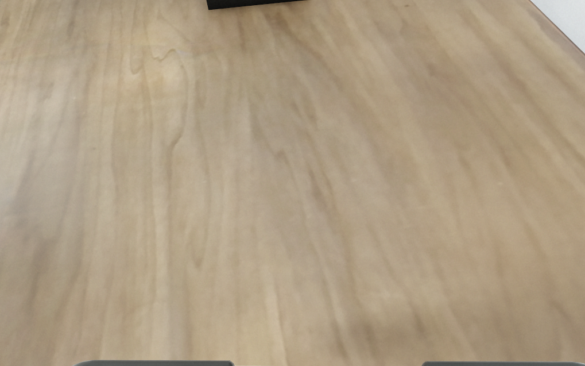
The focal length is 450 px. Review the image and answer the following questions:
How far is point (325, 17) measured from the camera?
0.486 meters

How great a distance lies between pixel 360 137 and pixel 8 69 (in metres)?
0.367

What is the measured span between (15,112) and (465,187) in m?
0.400

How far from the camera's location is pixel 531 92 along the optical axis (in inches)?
15.49

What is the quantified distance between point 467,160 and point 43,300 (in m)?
0.319

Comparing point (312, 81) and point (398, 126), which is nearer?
point (398, 126)

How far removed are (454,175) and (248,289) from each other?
17.6cm

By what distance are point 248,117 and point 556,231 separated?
9.93 inches

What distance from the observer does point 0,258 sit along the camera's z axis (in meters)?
0.320

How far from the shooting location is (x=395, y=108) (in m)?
0.391

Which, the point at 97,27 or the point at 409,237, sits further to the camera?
the point at 97,27

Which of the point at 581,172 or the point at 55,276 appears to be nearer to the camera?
the point at 55,276

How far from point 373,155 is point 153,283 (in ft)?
0.622

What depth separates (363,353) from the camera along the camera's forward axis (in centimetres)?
26.4

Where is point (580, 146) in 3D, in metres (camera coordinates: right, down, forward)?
(0.224, -0.029, 0.352)

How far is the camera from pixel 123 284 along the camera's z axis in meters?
0.301

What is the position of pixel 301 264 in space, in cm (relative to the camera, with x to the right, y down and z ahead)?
(0.6, 5.4, 30.3)

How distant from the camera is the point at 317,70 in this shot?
43.0 centimetres

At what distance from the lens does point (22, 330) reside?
285 mm

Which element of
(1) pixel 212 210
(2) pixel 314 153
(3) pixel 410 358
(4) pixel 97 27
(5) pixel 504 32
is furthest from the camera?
(4) pixel 97 27

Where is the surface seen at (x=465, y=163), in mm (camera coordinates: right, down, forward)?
(133, -15, 348)

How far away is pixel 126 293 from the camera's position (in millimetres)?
297

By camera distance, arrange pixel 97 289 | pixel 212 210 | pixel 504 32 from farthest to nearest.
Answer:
pixel 504 32 > pixel 212 210 > pixel 97 289
